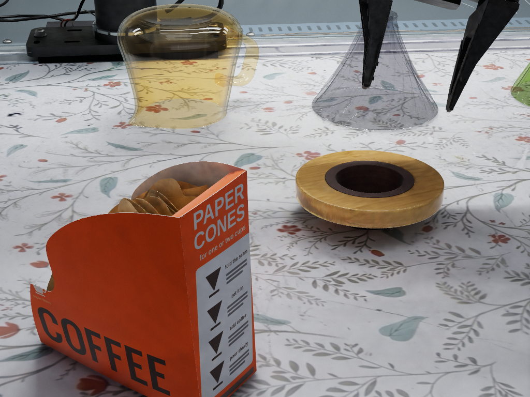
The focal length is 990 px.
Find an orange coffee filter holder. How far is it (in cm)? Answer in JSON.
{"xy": [182, 316], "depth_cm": 45.0}
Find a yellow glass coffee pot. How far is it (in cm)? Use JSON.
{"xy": [195, 50], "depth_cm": 77.9}
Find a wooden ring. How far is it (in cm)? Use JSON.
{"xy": [411, 200], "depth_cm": 63.8}
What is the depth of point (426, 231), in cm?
66.0
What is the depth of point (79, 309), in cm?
49.0
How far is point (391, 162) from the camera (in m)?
0.694
